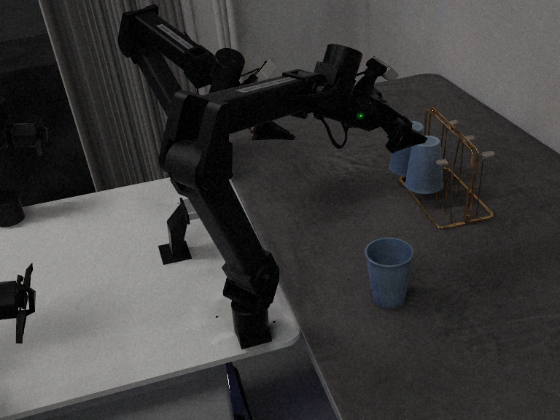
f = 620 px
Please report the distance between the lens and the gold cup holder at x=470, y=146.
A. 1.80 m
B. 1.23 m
B. 1.23 m
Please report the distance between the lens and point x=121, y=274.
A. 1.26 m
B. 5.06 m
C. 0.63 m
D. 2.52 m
A. 1.26 m
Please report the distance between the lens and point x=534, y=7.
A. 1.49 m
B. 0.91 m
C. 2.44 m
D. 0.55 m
A. 1.49 m
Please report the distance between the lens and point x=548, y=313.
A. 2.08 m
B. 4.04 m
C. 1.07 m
C. 1.07 m
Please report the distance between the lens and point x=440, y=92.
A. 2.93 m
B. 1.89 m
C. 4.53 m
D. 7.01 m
B. 1.89 m
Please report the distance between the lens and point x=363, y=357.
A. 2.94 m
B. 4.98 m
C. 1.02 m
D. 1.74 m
C. 1.02 m
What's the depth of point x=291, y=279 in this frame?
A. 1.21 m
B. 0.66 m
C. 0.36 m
A. 1.21 m
